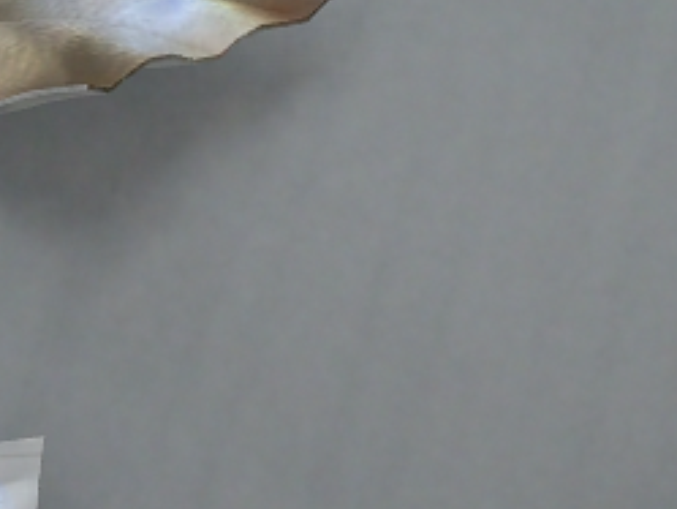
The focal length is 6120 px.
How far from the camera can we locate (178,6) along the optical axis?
60.5 cm

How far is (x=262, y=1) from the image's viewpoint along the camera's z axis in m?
0.61

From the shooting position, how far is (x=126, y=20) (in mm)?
604

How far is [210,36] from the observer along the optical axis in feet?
1.98

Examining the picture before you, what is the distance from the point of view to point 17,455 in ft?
1.76

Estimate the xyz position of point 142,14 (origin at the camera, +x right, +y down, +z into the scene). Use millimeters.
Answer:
(-19, -24, 604)

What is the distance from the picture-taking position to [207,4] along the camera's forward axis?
0.61m

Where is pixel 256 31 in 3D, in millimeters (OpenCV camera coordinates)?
(-8, -22, 605)

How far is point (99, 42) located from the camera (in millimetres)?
598

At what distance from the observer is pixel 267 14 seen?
0.61m

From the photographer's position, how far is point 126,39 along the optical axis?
23.65 inches

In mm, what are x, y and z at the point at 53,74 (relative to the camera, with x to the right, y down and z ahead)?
(-28, -17, 595)
